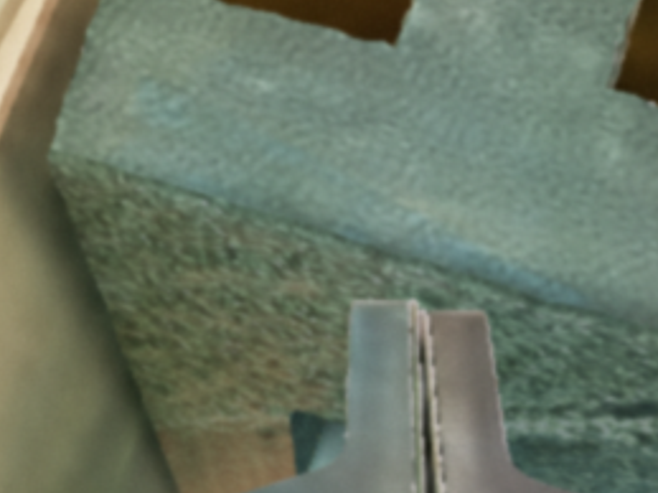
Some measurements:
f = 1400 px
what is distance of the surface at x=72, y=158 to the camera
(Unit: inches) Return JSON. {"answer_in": 9.5}
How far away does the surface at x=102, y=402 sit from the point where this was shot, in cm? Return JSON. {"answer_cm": 35.4}
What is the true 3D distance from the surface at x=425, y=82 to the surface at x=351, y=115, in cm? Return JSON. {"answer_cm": 1.5}
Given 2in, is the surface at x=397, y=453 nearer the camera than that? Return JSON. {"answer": false}
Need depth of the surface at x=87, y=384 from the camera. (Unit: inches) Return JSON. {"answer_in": 13.3}
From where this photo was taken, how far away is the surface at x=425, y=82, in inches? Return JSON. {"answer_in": 9.7}
